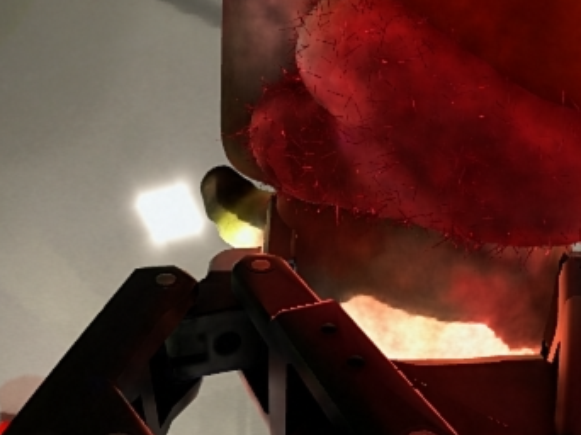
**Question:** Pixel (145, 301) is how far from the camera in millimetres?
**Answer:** 106 mm

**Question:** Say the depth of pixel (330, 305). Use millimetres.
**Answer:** 98 mm

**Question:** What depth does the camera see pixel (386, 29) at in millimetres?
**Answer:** 93 mm

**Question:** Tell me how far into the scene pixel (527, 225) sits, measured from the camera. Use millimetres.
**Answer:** 88 mm

